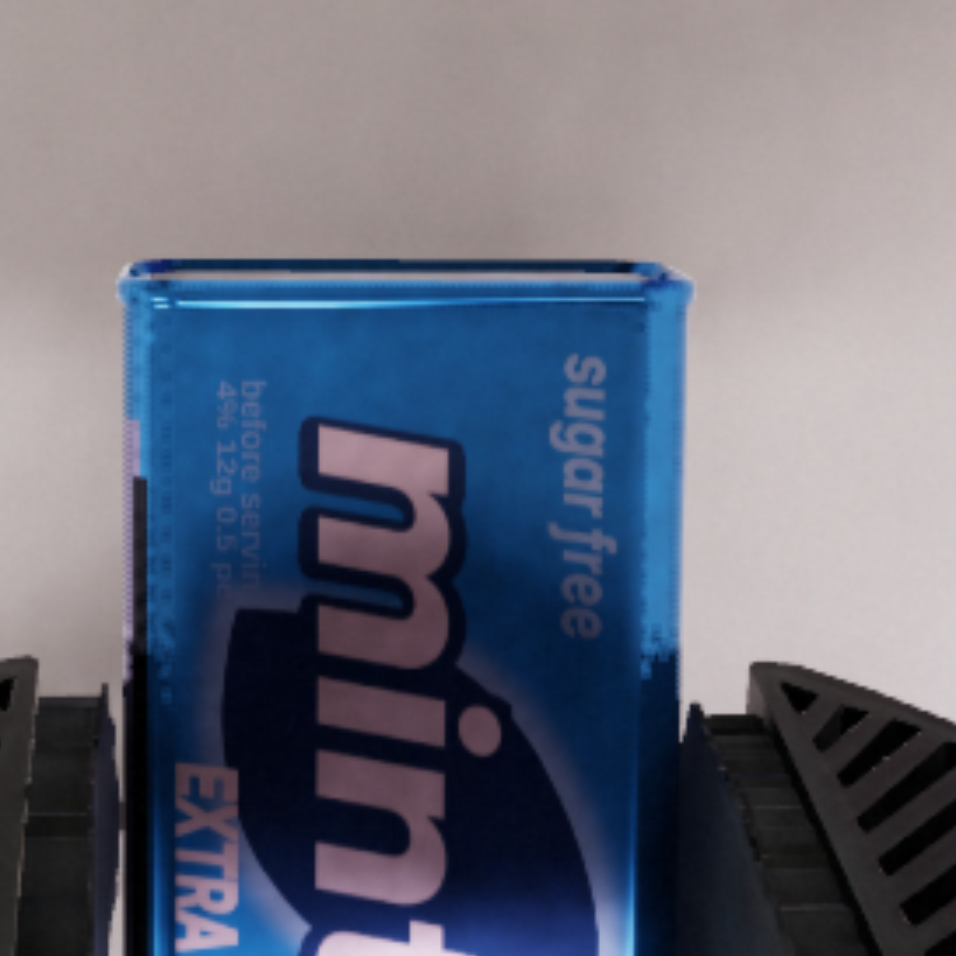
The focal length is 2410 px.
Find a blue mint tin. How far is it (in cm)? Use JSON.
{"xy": [302, 789], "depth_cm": 16.6}
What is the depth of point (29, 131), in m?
0.23
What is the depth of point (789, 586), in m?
0.24
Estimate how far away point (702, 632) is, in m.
0.24
